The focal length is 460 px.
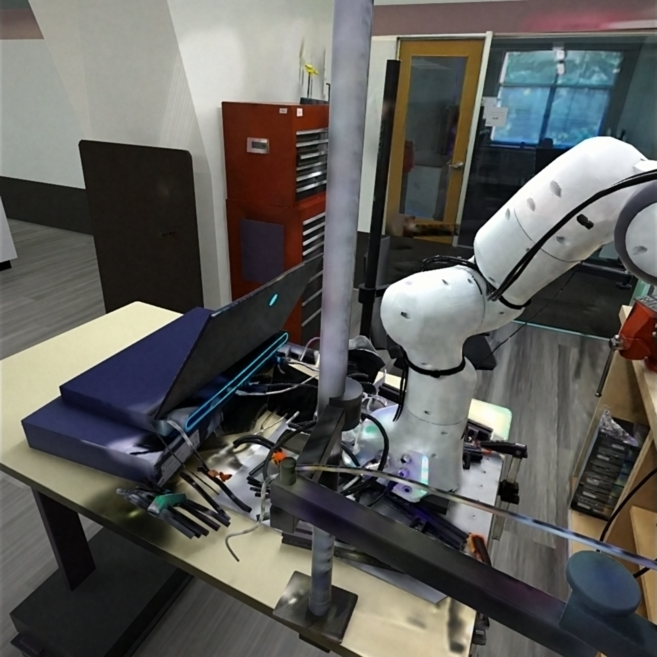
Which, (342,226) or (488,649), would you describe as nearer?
(342,226)

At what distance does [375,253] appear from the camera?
1.084m

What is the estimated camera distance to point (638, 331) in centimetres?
121.5

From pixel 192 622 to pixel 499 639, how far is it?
100.8 centimetres

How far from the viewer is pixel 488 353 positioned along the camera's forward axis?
2138 millimetres

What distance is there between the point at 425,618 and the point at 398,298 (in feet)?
1.477

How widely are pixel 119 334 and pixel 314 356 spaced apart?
0.575 m

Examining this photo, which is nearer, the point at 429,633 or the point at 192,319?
the point at 429,633

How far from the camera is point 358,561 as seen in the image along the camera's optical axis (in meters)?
0.702

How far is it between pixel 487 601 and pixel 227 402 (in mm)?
779

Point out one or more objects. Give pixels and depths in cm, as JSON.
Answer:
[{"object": "dark blue box", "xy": [70, 422], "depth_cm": 85.9}, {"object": "laptop", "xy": [189, 358], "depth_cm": 73.2}]

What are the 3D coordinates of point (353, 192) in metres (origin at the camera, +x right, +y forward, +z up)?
(0.020, 0.366, 0.109)

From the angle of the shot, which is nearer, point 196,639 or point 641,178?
point 641,178

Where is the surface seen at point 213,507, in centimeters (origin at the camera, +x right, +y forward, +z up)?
(-19.1, 76.1, -29.8)

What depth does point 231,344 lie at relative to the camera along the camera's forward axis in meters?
0.867

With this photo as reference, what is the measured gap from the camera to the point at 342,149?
1.144ft

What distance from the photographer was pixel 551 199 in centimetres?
48.1

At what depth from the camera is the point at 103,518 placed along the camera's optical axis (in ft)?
2.489
